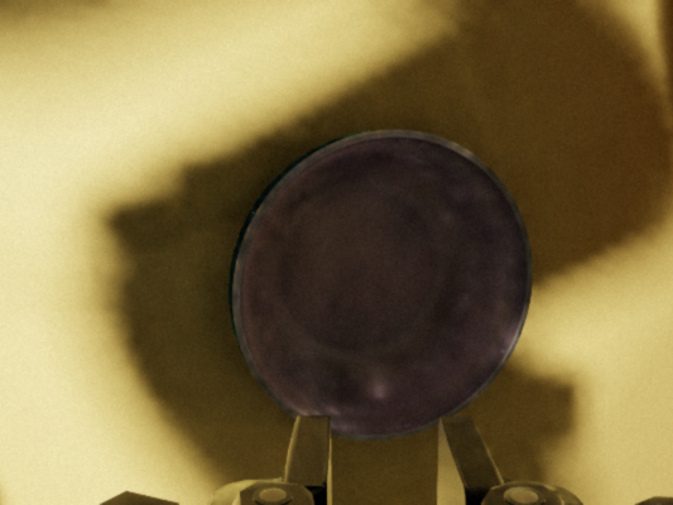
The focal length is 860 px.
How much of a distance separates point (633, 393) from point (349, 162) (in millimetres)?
189

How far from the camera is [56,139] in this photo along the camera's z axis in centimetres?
32.9

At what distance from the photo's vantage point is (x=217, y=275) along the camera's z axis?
1.160 feet

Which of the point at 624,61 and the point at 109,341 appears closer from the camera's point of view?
the point at 109,341

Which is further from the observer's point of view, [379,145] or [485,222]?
[485,222]

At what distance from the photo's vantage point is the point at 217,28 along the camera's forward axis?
0.34 m

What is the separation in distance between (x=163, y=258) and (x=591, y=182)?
194 mm

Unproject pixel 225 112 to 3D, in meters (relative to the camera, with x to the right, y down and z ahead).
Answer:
(-0.044, -0.056, 0.345)

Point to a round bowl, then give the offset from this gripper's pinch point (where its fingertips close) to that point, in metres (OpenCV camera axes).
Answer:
(328, 270), offset (-0.012, -0.034, 0.180)

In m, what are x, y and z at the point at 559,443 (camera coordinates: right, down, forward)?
(0.106, 0.090, 0.408)

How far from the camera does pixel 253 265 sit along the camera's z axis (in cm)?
33.1

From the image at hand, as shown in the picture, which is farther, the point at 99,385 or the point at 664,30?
the point at 664,30

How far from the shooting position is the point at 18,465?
1.127 ft

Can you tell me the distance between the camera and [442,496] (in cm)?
16.1

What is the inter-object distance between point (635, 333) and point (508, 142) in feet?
0.38

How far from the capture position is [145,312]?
0.35 metres

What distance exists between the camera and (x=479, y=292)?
1.172ft

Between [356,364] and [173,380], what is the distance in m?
0.08
